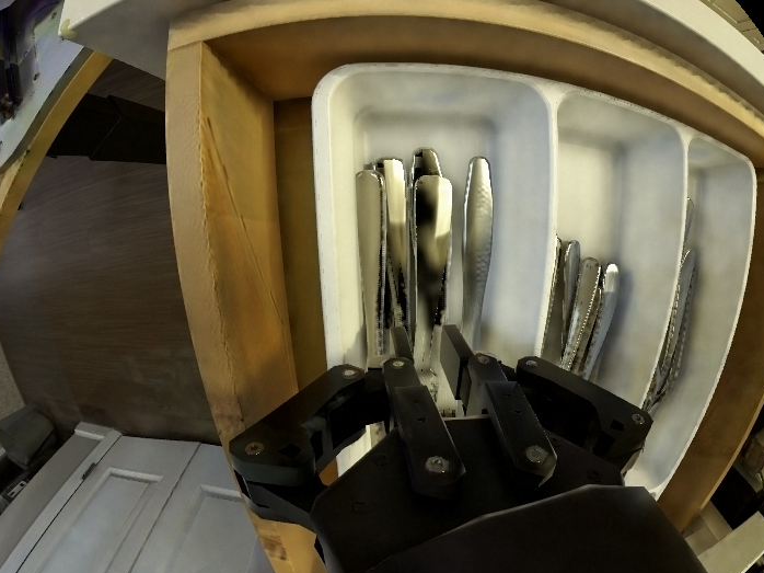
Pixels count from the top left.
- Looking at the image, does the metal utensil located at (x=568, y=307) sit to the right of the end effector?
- yes
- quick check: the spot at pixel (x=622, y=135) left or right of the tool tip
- right
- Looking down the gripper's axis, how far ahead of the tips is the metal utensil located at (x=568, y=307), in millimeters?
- 15 millimeters
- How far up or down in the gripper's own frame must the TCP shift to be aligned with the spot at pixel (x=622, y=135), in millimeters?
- up: 123 millimeters
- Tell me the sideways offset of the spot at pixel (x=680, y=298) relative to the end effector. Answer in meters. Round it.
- right: 0.20 meters
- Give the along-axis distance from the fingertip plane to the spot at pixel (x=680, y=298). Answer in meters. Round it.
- 0.01 meters
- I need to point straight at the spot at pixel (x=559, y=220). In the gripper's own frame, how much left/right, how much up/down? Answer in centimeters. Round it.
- right: 8 centimeters, then up: 7 centimeters
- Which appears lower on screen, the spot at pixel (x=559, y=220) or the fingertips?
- the fingertips
